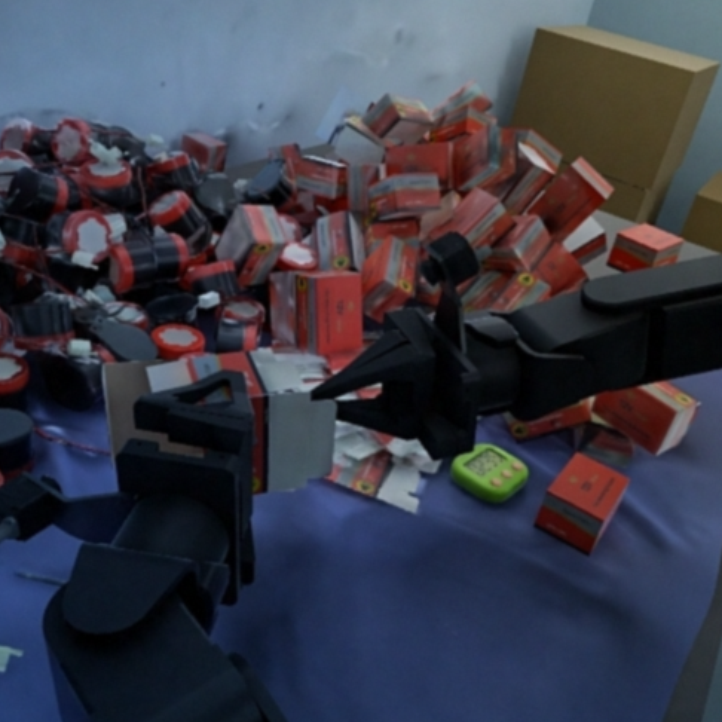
Query: Which is at less depth: the point at (82, 187) or the point at (560, 501)?
Result: The point at (560, 501).
Query: Measure how far the buzzer located at (128, 348) and the point at (308, 174) are from each other.
Result: 0.40 meters.
Query: how far between the point at (262, 235) and the point at (141, 516)
Result: 0.51 meters.
Query: need distance the point at (560, 501) to the point at (100, 170)
Result: 0.60 meters.
Query: What depth would a depth sensor at the camera report for the point at (308, 174)?
Result: 1.06 meters.
